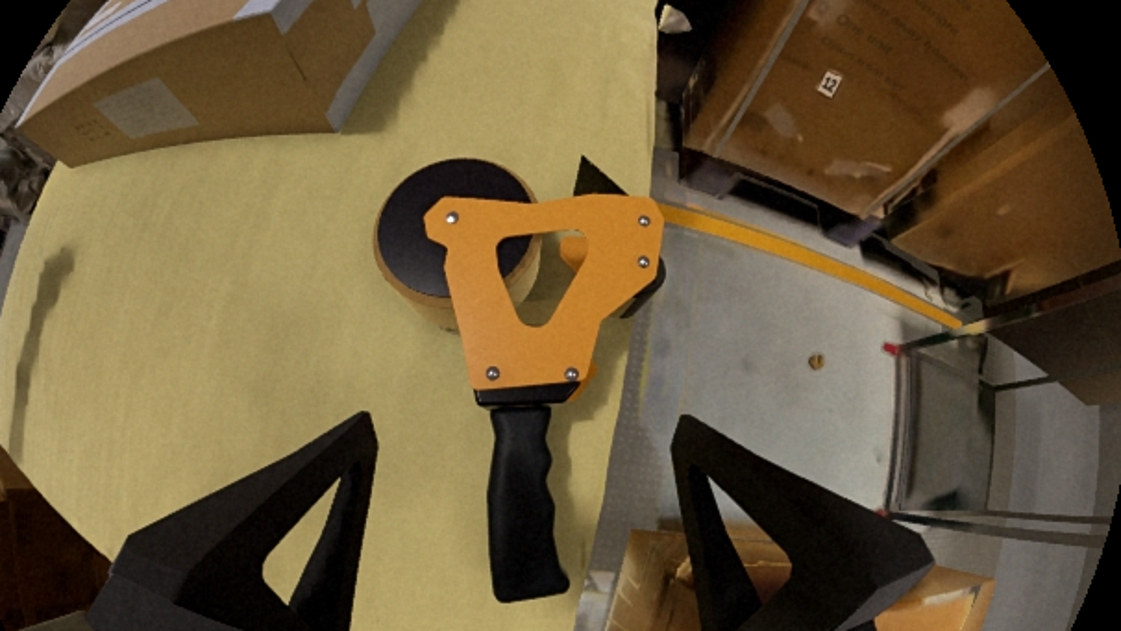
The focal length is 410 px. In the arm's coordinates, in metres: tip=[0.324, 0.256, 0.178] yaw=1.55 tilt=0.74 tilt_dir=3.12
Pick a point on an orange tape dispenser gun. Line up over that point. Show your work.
Orange tape dispenser gun: pixel (444, 224)
Going straight down, the gripper lands at: (522, 430)
Error right in the picture ≈ -0.045 m
Error up in the picture ≈ 0.110 m
Picture right, in the arm's axes = (cos(yaw), sin(yaw)) = (cos(1.55), sin(1.55)) = (0.021, 1.000)
Picture up, in the arm's axes = (-sin(yaw), cos(yaw)) = (-1.000, 0.021)
Move = error right × picture right + error up × picture up = -0.045 × (0.021, 1.000) + 0.110 × (-1.000, 0.021) = (-0.111, -0.043) m
Goal = tip + move = (0.324, 0.256) + (-0.111, -0.043) = (0.213, 0.213) m
Distance to move = √((-0.111)² + (-0.043)²) = 0.119 m
Lined up already (within 0.02 m)? 0.119 ≥ 0.02, so no
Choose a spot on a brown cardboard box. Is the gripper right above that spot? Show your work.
Brown cardboard box: pixel (276, 17)
Going straight down, the gripper lands at: (522, 430)
Error right in the picture ≈ -0.169 m
Error up in the picture ≈ 0.251 m
Picture right, in the arm's axes = (cos(yaw), sin(yaw)) = (cos(1.55), sin(1.55)) = (0.021, 1.000)
Picture up, in the arm's axes = (-sin(yaw), cos(yaw)) = (-1.000, 0.021)
Move = error right × picture right + error up × picture up = -0.169 × (0.021, 1.000) + 0.251 × (-1.000, 0.021) = (-0.255, -0.164) m
Goal = tip + move = (0.324, 0.256) + (-0.255, -0.164) = (0.069, 0.092) m
Distance to move = √((-0.255)² + (-0.164)²) = 0.303 m
Lined up (within 0.02 m)? 0.303 ≥ 0.02, so no
